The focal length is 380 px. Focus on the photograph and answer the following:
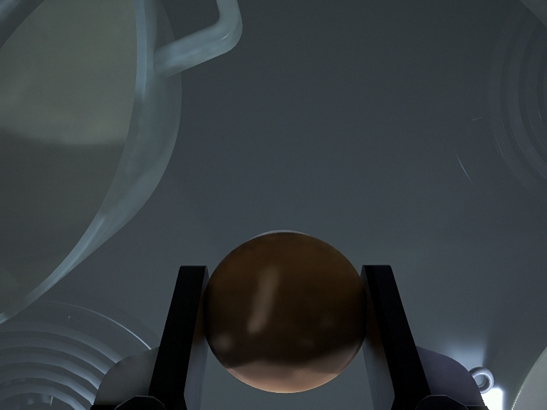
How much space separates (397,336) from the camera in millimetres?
87

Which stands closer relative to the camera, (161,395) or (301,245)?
(161,395)

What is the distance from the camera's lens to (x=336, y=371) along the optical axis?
10.2 centimetres

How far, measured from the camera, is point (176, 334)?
0.087 meters

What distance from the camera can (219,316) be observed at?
10.0 cm

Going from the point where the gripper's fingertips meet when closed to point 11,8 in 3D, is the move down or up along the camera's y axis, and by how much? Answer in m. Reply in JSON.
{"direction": "up", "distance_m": 0.080}

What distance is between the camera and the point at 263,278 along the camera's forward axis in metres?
0.099

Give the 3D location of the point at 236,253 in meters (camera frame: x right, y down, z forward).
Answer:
(-0.009, 0.013, 0.098)

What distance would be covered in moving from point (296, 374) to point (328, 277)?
0.028m

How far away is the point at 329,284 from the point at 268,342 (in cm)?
2.2

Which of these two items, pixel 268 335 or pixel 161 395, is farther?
pixel 268 335

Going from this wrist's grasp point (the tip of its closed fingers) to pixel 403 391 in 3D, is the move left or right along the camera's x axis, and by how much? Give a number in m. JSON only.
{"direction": "right", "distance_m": 0.023}

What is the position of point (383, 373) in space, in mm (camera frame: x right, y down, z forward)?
(24, 37, 85)

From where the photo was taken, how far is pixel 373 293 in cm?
9.7

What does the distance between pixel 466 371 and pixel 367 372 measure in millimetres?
25

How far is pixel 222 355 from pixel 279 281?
0.025m

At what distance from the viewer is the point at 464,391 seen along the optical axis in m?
0.080

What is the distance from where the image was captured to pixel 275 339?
0.330 ft

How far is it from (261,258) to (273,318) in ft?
0.053

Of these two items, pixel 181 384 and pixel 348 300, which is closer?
pixel 181 384

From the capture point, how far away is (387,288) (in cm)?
9.8

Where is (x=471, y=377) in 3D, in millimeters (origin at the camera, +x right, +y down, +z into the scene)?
(43, 37, 83)

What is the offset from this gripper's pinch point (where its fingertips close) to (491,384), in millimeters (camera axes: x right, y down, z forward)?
(67, 36, 10)

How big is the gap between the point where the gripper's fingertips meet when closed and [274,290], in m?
0.015

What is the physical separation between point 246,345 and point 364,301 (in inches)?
1.30
